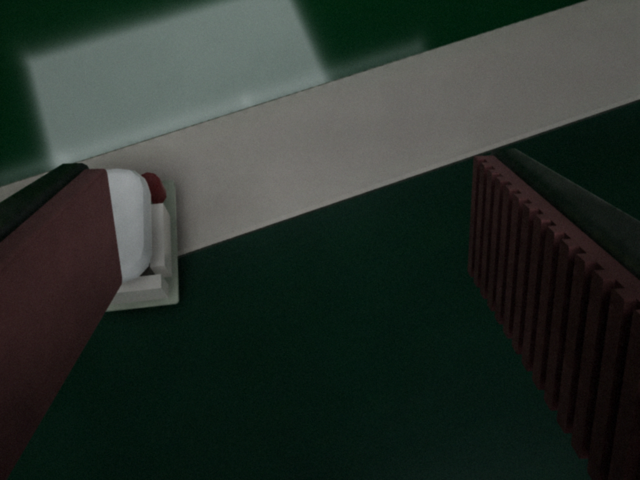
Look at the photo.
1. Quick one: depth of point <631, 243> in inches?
roughly 2.6 inches
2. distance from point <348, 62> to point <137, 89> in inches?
roughly 2.7 inches
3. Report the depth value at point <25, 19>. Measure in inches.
roughly 9.1 inches
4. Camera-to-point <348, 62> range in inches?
roughly 8.7 inches
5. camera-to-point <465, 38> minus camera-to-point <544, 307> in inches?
roughly 5.9 inches
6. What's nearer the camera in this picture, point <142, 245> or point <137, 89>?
point <142, 245>
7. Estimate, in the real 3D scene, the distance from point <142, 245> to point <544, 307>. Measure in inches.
roughly 4.6 inches
